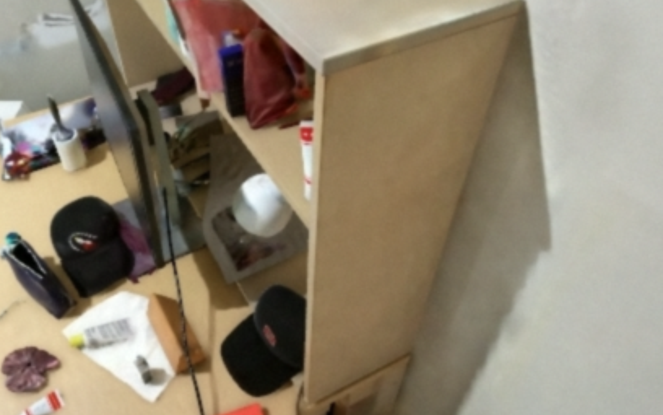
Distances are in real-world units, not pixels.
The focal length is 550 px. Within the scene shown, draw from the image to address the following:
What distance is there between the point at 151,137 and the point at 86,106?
2.150 feet

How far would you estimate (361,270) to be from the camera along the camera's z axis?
0.82 metres

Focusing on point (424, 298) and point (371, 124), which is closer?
point (371, 124)

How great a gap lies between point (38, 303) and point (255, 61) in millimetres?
792

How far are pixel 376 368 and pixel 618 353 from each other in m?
0.52

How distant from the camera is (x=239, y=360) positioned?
110.5 cm

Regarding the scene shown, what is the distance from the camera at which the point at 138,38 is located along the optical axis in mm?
1611

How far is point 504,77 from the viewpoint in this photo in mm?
664

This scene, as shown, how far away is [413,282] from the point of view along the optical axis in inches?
37.00

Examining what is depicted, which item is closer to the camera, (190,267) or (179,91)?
(190,267)

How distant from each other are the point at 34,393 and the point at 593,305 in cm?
98.5

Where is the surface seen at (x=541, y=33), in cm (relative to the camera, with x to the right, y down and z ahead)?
(22.0, -18.4, 59.8)

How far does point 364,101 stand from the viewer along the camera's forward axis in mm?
573

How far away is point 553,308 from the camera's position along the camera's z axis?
74.2cm

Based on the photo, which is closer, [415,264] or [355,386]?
[415,264]

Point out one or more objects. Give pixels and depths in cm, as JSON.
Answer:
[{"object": "purple scrunchie", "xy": [21, 376], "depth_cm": 102.9}, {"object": "computer monitor", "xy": [135, 137], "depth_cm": 81.4}, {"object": "black cap", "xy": [255, 355], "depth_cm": 110.9}, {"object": "dark red bag", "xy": [275, 100], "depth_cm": 83.7}]

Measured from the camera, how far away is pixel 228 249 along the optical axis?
1.24m

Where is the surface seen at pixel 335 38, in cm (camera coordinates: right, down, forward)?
(0.3, -16.4, 52.5)
